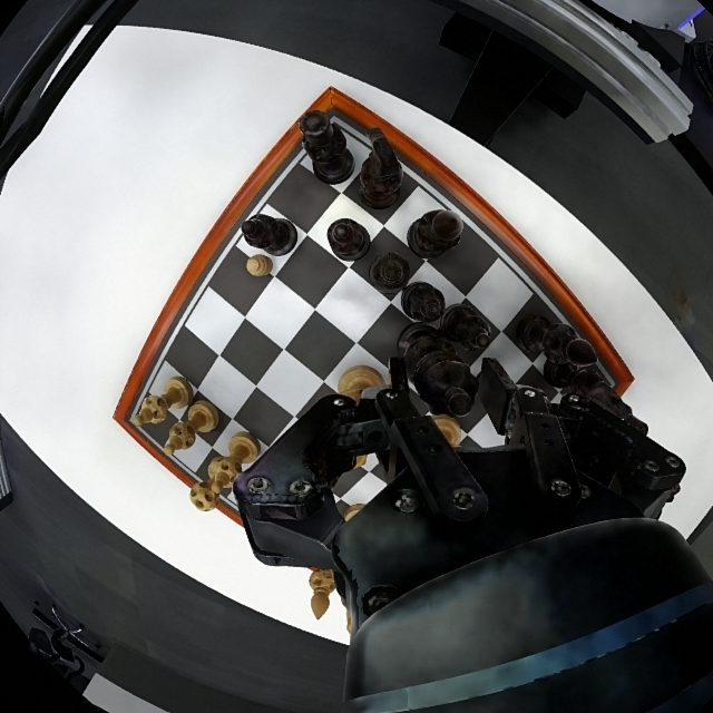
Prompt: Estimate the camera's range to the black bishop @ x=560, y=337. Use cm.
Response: 18.4 cm

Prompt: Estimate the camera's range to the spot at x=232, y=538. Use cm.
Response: 32.9 cm

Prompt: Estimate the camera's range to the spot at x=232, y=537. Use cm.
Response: 32.8 cm

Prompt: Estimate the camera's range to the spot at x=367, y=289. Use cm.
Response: 23.9 cm

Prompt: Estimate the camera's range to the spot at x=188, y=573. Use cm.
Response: 35.5 cm

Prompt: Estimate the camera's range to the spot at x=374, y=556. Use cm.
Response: 6.1 cm

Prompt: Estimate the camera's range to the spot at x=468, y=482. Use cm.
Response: 7.3 cm

